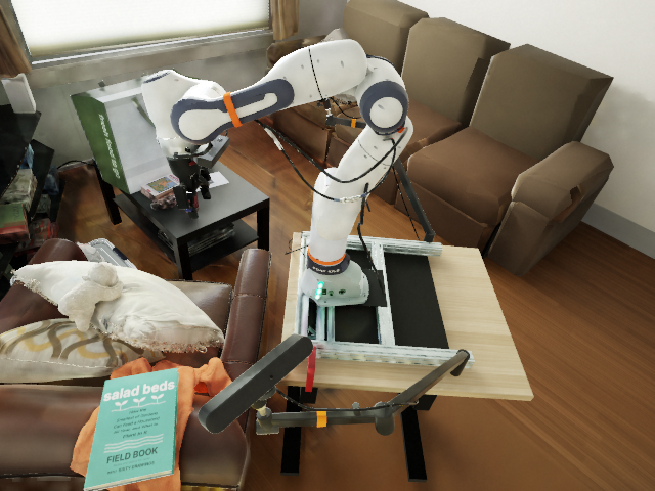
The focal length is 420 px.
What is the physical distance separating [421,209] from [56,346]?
1.219 metres

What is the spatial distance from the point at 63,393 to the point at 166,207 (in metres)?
1.230

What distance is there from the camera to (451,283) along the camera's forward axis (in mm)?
1517

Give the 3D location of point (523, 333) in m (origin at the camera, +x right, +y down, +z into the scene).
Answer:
(1.077, 0.487, 2.334)

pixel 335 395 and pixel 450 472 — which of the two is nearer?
pixel 450 472

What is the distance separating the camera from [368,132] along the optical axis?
3.303 ft

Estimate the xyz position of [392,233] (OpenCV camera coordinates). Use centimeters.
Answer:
(43.9, -7.9, 286.7)

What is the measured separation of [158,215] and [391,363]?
54.44 inches

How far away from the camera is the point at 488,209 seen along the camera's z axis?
2.493m

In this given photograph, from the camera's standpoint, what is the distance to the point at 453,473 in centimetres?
175.0

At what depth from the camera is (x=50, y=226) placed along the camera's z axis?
2.448 meters

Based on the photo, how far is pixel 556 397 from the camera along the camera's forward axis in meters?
2.061

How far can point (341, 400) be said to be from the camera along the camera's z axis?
6.357 feet

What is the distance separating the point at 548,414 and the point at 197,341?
165.7 centimetres

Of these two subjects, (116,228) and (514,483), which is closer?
(514,483)

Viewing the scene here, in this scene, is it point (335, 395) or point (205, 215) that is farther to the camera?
point (205, 215)

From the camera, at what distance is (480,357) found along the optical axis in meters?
1.294
